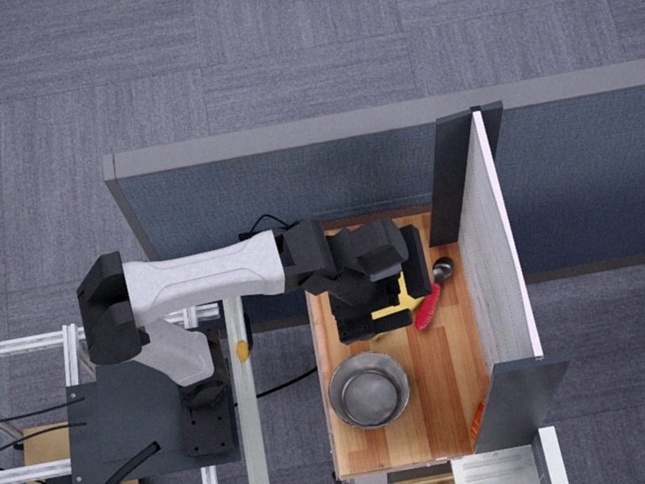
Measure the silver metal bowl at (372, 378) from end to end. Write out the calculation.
True span ≈ 11.9 cm
Opposite edges: (341, 418), (397, 362)
Span in pixels = √((397 - 341)² + (418 - 362)²) = 79 px
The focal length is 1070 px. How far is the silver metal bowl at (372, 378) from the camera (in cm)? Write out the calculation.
Depth = focal length × true span / span in pixels = 1070 × 11.9 / 79 = 161.2 cm
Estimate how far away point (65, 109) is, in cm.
258.9
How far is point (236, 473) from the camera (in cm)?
220.6
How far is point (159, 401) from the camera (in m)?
1.646
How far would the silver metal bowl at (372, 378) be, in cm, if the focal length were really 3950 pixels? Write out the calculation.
Depth = focal length × true span / span in pixels = 3950 × 11.9 / 79 = 595.0 cm
